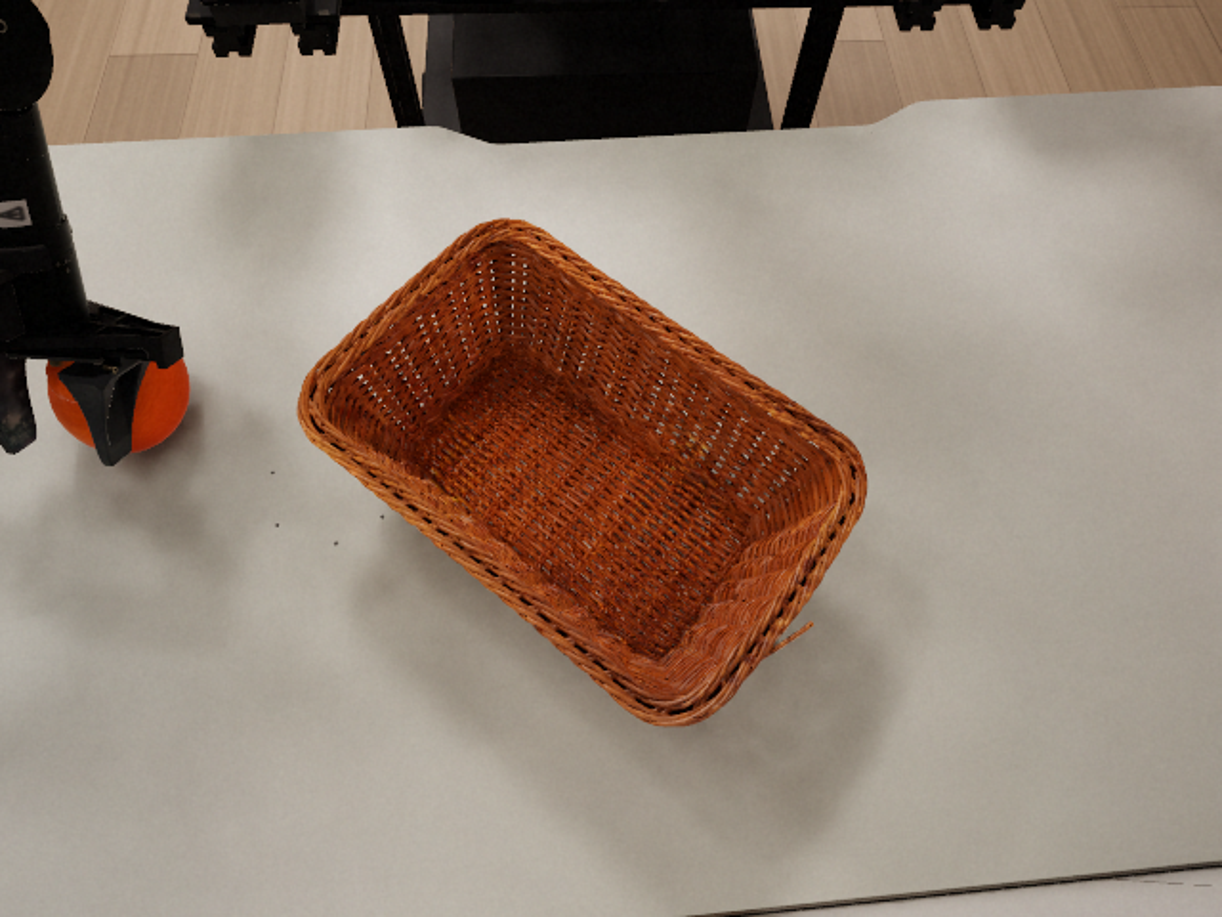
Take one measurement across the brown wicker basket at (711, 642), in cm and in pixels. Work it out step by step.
True span ≈ 19.5 cm
Edges: (485, 587), (698, 336)
Span in the image = √((698 − 485)² + (587 − 336)²) = 329 px
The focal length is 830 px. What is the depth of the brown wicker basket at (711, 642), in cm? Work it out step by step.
Distance from the camera = focal length × true span ÷ span in the image = 830 × 19.5 ÷ 329 = 49.2 cm
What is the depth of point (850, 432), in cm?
58.5
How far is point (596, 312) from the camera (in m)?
0.53
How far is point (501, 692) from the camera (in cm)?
50.5
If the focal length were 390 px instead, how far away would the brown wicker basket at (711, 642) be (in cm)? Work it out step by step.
Distance from the camera = focal length × true span ÷ span in the image = 390 × 19.5 ÷ 329 = 23.1 cm
